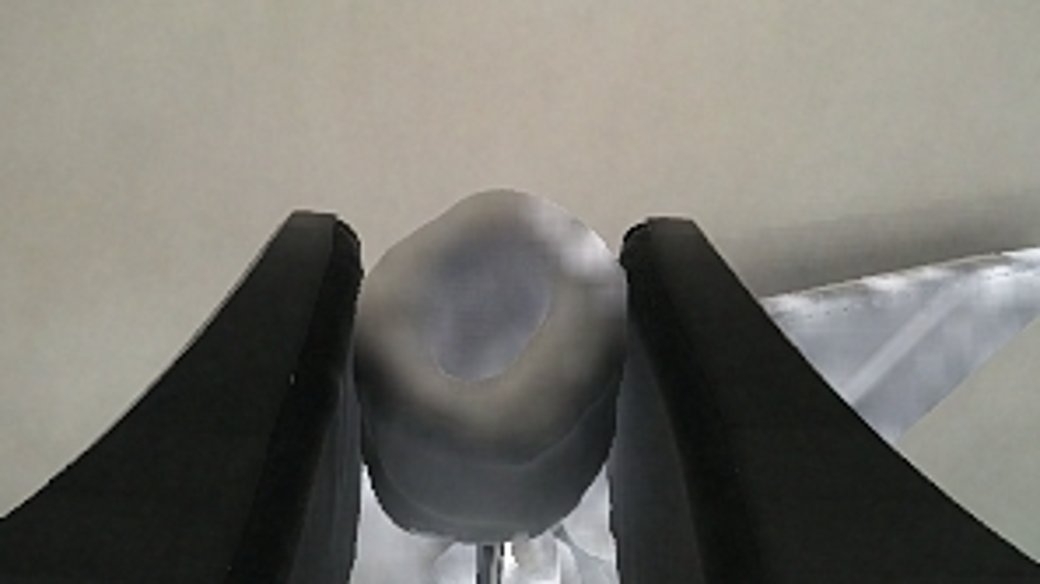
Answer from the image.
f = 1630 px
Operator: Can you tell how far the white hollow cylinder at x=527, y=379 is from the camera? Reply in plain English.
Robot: From where the picture was taken, the white hollow cylinder at x=527, y=379 is about 10.0 centimeters away.
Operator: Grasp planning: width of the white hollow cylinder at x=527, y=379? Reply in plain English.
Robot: The breadth of the white hollow cylinder at x=527, y=379 is about 1.7 centimeters.
